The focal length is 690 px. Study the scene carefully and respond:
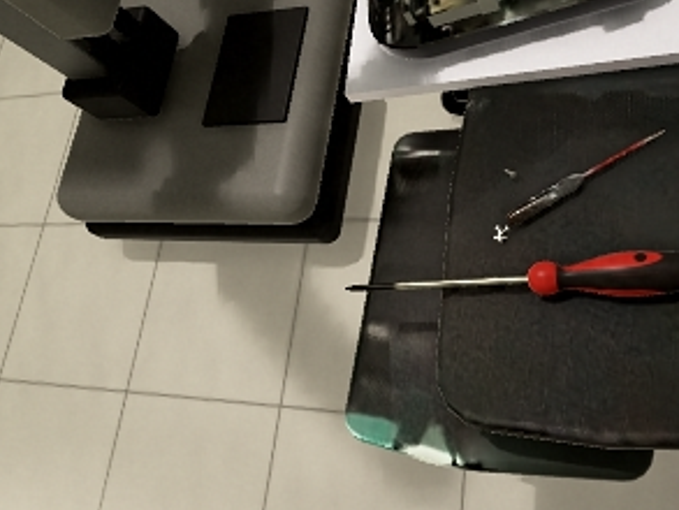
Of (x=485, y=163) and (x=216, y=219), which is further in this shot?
(x=216, y=219)

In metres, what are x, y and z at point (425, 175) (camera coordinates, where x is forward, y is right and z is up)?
(0.649, 0.081, 0.076)

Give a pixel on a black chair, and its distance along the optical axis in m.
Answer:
(587,388), 0.481 m

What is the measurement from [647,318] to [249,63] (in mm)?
780

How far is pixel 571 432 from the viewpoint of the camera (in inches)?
18.87

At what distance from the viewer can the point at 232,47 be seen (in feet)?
3.621

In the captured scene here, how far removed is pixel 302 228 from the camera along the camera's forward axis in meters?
1.064

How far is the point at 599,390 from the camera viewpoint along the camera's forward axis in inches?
18.79

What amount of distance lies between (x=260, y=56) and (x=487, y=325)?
0.695 metres

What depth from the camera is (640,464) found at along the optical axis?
0.503 meters

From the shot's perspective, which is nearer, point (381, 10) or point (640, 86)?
point (640, 86)

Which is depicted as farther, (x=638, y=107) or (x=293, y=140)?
(x=293, y=140)

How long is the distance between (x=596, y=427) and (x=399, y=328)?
0.653 ft

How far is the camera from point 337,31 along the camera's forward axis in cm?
107.2

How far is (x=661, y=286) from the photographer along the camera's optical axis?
1.498 feet

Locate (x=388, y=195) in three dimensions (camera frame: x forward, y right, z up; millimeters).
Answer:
(661, 47, 57)

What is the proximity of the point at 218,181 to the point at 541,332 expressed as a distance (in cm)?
65.1

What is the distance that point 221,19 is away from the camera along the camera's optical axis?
114.4 centimetres
